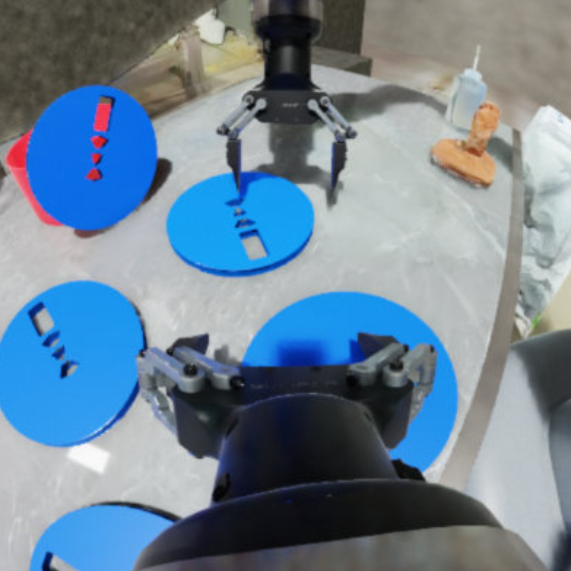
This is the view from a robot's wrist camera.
Which is the far one, the white squeeze bottle located at (463, 108) or pixel (21, 370)?
I'd go with the white squeeze bottle located at (463, 108).

How far does pixel (405, 560) lie from the point of view of this shot?
Around 2 centimetres.

what is distance of pixel (288, 64) to the camera
That's 26 centimetres.

I'd like the distance from the camera to pixel (465, 427).
Looks like 24 centimetres.

